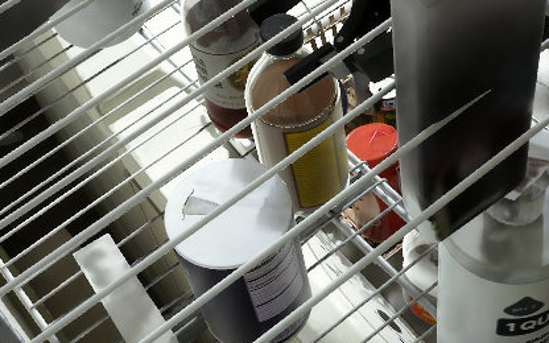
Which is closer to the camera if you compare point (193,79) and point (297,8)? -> point (193,79)
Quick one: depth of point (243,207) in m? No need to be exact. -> 0.63
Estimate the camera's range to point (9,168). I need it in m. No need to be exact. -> 2.46
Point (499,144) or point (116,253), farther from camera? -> point (116,253)
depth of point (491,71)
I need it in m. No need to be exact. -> 0.34
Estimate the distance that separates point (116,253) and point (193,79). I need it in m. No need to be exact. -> 0.21
